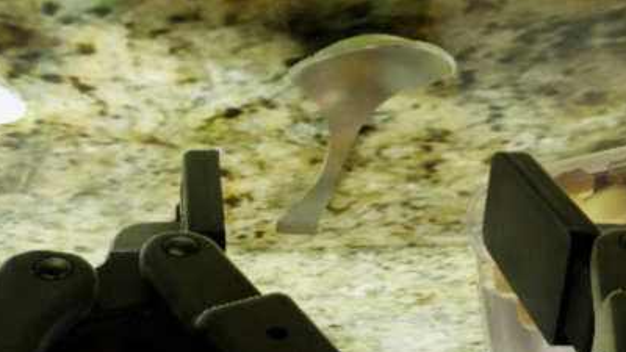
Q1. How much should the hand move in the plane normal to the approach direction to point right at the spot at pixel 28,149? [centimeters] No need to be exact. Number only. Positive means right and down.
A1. -8, 2

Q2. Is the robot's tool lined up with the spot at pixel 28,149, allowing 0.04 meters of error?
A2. No

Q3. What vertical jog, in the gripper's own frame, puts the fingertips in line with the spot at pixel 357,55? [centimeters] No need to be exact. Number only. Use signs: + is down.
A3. -2

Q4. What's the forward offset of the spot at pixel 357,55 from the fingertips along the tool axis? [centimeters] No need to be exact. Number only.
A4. 2

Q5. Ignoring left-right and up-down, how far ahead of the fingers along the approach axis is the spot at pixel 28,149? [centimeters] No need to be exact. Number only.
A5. 7

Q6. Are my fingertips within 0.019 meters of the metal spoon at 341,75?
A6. No

